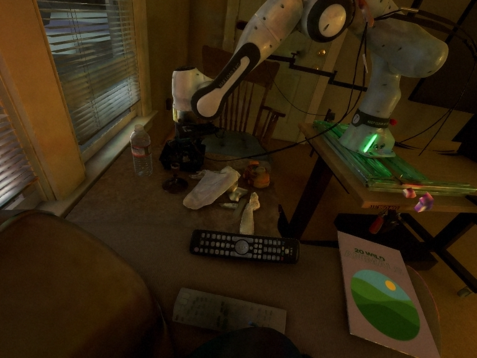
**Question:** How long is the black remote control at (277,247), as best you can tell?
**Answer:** 21.6 centimetres.

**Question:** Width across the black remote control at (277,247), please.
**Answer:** 4.9 centimetres.

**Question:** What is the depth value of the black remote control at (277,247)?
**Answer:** 42.3 centimetres.

